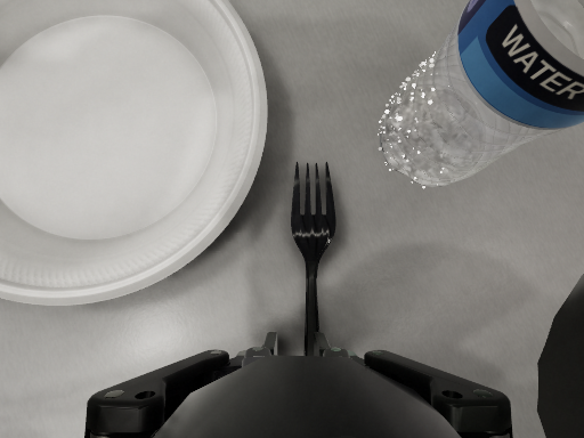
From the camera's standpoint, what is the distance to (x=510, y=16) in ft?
0.287

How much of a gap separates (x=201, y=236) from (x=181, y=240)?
0.013 meters

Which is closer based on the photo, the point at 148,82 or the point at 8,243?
the point at 8,243

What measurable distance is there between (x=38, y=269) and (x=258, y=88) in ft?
0.532

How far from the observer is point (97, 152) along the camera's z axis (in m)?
0.201

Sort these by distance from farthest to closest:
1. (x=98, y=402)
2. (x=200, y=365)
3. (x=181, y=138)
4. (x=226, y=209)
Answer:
(x=181, y=138) > (x=226, y=209) > (x=200, y=365) > (x=98, y=402)

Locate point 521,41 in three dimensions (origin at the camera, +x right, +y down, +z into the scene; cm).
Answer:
(6.5, -5.0, 8.7)

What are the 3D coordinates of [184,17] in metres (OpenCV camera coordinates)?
(-0.070, -0.131, 0.201)

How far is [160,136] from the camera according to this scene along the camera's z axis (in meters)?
0.204

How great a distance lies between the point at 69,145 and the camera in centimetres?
20.1

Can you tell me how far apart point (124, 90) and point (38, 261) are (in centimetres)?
11.9

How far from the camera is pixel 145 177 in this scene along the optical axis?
0.200 m

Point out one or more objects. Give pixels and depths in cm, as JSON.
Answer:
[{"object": "black fork", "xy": [303, 233], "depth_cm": 18.7}]

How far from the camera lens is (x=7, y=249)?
17.8 centimetres

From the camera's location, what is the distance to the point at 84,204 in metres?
0.197

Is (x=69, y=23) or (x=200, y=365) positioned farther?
(x=69, y=23)

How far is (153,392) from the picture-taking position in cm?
10.0

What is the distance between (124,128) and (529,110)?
0.708 feet
